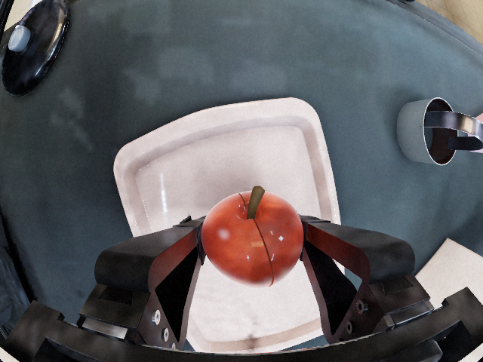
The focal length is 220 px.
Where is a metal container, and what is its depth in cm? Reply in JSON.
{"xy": [410, 129], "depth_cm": 13.5}
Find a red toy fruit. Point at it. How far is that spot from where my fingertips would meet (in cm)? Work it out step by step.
Where the fingertips would meet: at (251, 226), depth ≈ 12.5 cm
Red toy fruit: at (255, 226), depth ≈ 9.1 cm
Ahead = object depth - fingertip depth = 9.1 - 12.5 = -3.4 cm
Right of the fingertips ≈ 0.0 cm
Down from the fingertips ≈ -0.7 cm
Total distance = √(ahead² + right² + down²) = √((-3.4)² + 0.0² + (-0.7)²) = 3.5 cm
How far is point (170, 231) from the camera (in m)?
0.09
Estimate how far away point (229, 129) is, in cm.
14.3
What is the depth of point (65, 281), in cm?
16.6
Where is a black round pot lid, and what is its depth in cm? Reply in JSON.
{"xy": [37, 53], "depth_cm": 11.5}
